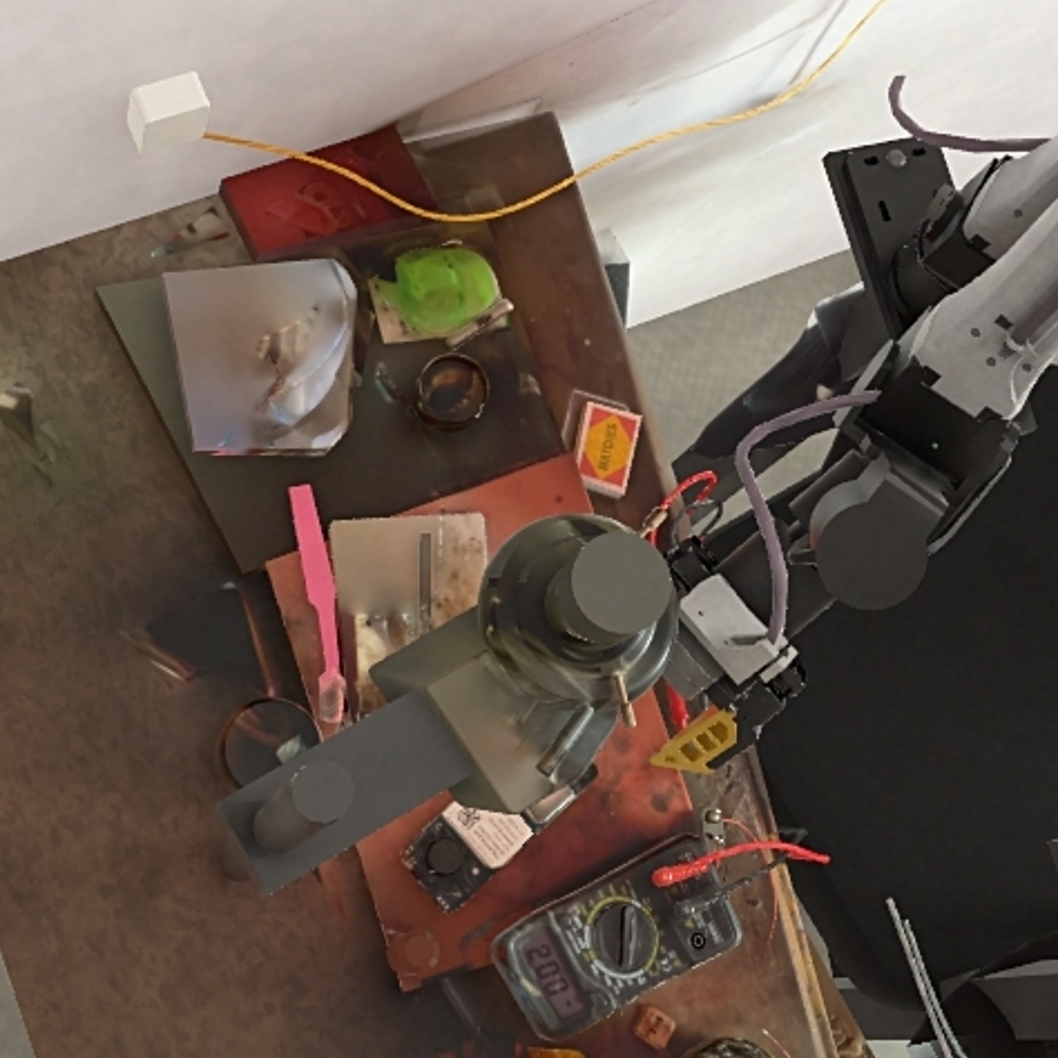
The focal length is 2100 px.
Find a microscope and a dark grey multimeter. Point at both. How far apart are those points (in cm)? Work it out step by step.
Microscope: pixel (512, 724), depth: about 103.7 cm
Dark grey multimeter: pixel (617, 965), depth: about 115.0 cm
Gap across the image: about 15.9 cm
Depth gap = 115.0 - 103.7 = 11.3 cm
Total distance = sqrt(gap across the image^2 + depth gap^2) = sqrt(15.9^2 + 11.3^2) = 19.5 cm
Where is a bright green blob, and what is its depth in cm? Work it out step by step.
Location: (429, 300)
Edge pixels: (386, 302), (490, 271)
Size in the image = sqrt((490 - 386)^2 + (302 - 271)^2) = 109 px
Actual size: about 6.8 cm
Distance from the camera = focal length * actual size / size in the image = 2100 * 6.8 / 109 = 131.0 cm
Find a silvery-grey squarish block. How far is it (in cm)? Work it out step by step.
Location: (248, 358)
Edge pixels: (257, 265), (273, 454)
Size in the image = sqrt((273 - 257)^2 + (454 - 265)^2) = 190 px
Actual size: about 11.2 cm
Distance from the camera = focal length * actual size / size in the image = 2100 * 11.2 / 190 = 123.8 cm
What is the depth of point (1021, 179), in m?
1.170
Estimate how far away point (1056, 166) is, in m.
1.117
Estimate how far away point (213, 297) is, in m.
1.205
